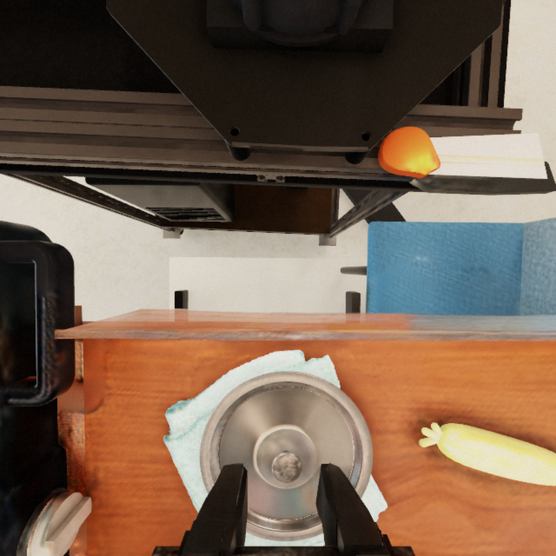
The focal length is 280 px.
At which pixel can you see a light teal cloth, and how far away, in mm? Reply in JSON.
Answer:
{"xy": [182, 413], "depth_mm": 166}

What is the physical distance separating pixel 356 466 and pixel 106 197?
0.519m

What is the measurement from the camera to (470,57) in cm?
18.5

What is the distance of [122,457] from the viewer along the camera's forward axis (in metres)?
0.171

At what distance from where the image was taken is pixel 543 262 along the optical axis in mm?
337

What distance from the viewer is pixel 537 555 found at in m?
0.172

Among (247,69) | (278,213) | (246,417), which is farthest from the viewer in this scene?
(278,213)

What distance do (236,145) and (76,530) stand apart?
23.1 cm

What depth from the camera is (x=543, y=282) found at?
337mm

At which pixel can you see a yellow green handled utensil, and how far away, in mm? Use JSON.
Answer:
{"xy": [455, 440], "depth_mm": 152}

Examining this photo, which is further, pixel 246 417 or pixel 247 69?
pixel 246 417

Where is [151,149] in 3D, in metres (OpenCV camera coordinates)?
(-0.076, -0.077, 0.167)

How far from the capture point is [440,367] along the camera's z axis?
0.168 meters

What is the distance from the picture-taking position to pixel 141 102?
16.7 cm

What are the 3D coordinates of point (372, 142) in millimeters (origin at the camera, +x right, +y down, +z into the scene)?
(49, -71, 144)

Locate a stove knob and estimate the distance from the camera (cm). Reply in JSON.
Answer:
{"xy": [58, 514], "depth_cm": 15.0}

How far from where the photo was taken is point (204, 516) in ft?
0.366

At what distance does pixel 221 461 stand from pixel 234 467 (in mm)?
30

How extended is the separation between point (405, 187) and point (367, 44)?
9.9 cm
